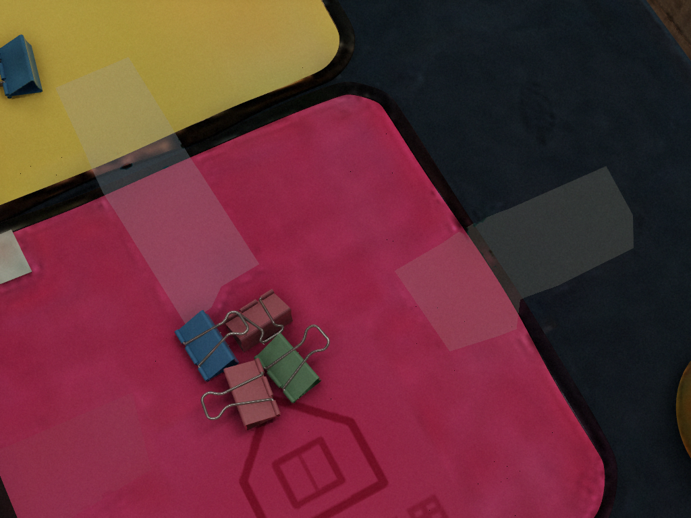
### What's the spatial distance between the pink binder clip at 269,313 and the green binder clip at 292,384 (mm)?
40 mm

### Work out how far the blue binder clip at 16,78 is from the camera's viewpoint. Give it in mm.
567 mm

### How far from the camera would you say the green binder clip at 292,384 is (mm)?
519 mm

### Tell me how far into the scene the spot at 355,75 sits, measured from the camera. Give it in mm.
606 mm

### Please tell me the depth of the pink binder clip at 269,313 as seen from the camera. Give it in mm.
527 mm

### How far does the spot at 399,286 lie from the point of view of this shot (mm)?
554 mm

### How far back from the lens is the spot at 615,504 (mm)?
524 mm

